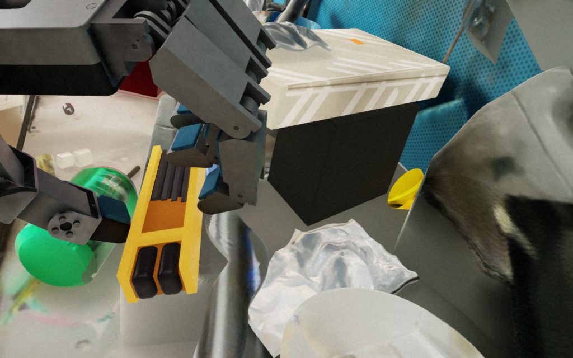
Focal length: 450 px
> Which is more close to camera, the spot at pixel column 301, row 250 or the spot at pixel column 525, row 251?
The spot at pixel column 525, row 251.
> Seen from the camera, which is farther off, the spot at pixel column 413, row 227 or the spot at pixel column 151, row 258?
The spot at pixel column 413, row 227.
> From the camera, how far is the spot at pixel column 484, row 186? Report lengths in inches.
About 15 inches.
> how far between the spot at pixel column 525, row 251 and the spot at pixel column 301, row 250
Report lengths in inches.
About 7 inches.
